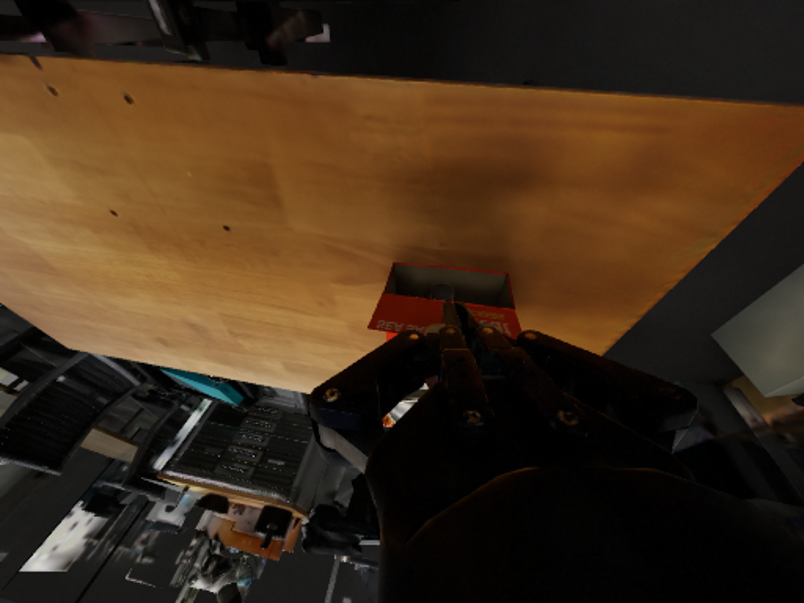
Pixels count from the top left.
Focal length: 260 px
The horizontal offset in the image from the tool tip to point (551, 203) is 105 mm right.
Lining my fingers up with point (167, 151) takes a sideways move of 273 mm left.
Seen from the wrist camera, point (737, 149) is offset from the fingertips by 214 mm right.
Point (551, 203) lies ahead of the gripper tips, along the gripper axis, by 99 mm.
For the fingertips to be even with point (737, 149), the arm must advance 64 mm.
